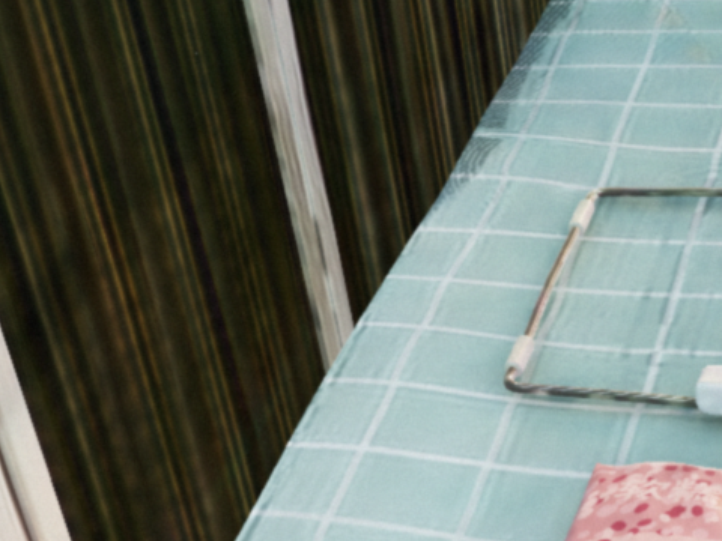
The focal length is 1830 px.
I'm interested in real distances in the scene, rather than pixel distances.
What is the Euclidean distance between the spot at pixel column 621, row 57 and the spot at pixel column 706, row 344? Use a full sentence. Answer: From the spot at pixel column 621, row 57 to the spot at pixel column 706, row 344 it is 0.248 m.
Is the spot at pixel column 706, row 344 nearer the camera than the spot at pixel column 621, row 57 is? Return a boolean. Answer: true
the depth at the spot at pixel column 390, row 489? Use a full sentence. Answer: The z-distance from the camera to the spot at pixel column 390, row 489 is 0.664 m.
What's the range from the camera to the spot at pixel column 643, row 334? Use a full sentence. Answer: The distance from the camera to the spot at pixel column 643, row 334 is 0.724 m.
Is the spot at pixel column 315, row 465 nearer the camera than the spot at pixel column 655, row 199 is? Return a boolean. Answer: true
